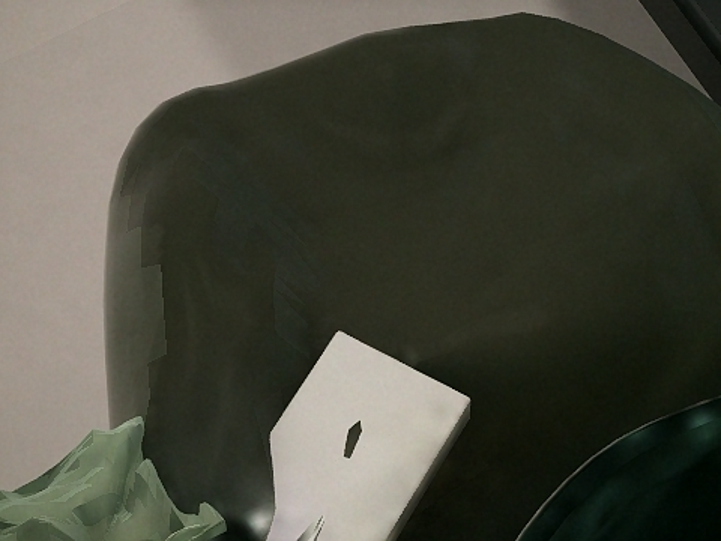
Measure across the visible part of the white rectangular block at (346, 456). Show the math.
Actual size ≈ 4.0 cm
Opposite edges: (280, 416), (419, 500)
Apparent size = √((419 - 280)² + (500 - 416)²) = 162 px
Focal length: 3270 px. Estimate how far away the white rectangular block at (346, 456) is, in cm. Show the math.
Depth = focal length × actual size / apparent size = 3270 × 4.0 / 162 = 80.7 cm
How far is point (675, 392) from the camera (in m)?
0.87
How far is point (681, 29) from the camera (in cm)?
98.8
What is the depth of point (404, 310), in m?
0.84
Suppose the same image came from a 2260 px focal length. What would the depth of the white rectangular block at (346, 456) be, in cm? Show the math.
Depth = focal length × actual size / apparent size = 2260 × 4.0 / 162 = 55.8 cm
